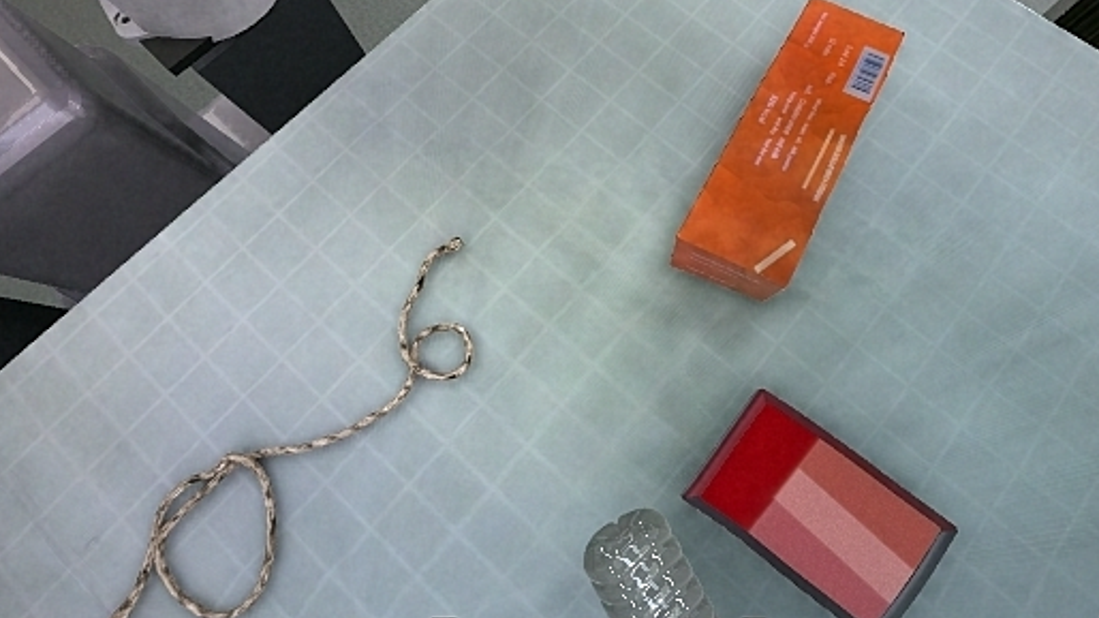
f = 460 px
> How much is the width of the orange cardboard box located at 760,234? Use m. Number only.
0.081
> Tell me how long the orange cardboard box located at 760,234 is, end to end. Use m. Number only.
0.237
